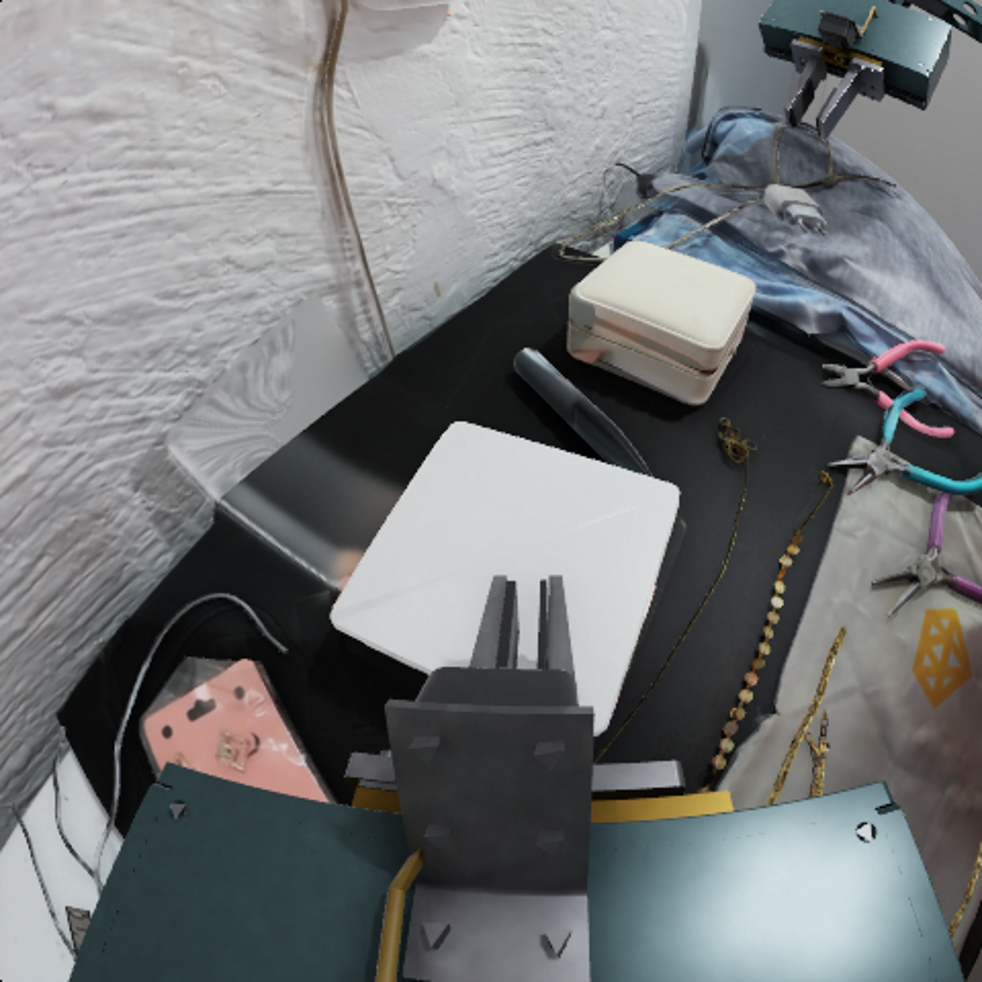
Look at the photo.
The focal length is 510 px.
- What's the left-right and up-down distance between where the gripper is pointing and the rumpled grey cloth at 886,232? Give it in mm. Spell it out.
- right two hundred ninety-five millimetres, up one hundred forty-four millimetres
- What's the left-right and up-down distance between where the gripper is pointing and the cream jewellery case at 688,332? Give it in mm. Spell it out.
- right eighty-one millimetres, up fifty-eight millimetres
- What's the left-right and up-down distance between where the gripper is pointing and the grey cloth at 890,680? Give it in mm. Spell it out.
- right one hundred sixty-seven millimetres, down sixty-three millimetres
